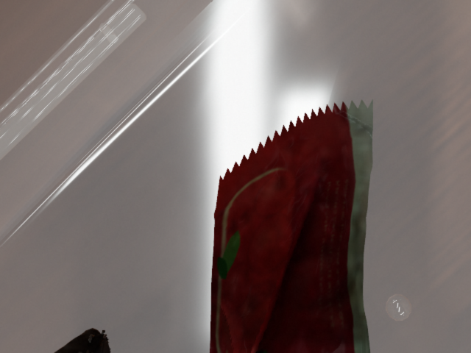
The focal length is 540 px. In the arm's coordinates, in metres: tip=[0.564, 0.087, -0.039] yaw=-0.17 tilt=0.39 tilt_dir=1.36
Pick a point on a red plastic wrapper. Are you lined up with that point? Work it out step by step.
Red plastic wrapper: at (280, 292)
Where the gripper would land: (290, 337)
Gap right in the picture ~ -0.003 m
Gap up in the picture ~ 0.009 m
Picture right, in the arm's axes = (cos(yaw), sin(yaw)) = (cos(-0.17), sin(-0.17)) = (0.986, -0.169)
Picture up, in the arm's axes = (-sin(yaw), cos(yaw)) = (0.169, 0.986)
Move = gap right * picture right + gap up * picture up = -0.003 * (0.986, -0.169) + 0.009 * (0.169, 0.986) = (-0.001, 0.009) m
New position = tip + move = (0.564, 0.087) + (-0.001, 0.009) = (0.563, 0.096) m
Length of the move = sqrt((-0.001)**2 + 0.009**2) = 0.009 m
Lined up (within 0.02 m)? 0.009 < 0.02, so yes
